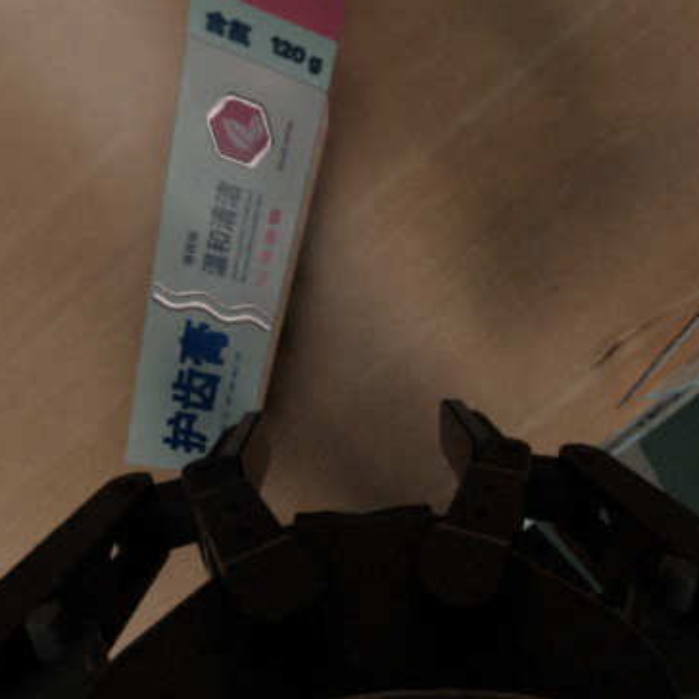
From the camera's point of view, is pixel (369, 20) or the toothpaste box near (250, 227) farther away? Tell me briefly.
As for the toothpaste box near (250, 227) and pixel (369, 20), the farther away is pixel (369, 20).

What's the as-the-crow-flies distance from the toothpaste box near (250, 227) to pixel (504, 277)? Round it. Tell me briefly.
Taking depth into account, the toothpaste box near (250, 227) and pixel (504, 277) are 16 cm apart.

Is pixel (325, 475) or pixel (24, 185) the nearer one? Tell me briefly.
Of pixel (24, 185) and pixel (325, 475), the one nearer the lens is pixel (24, 185).

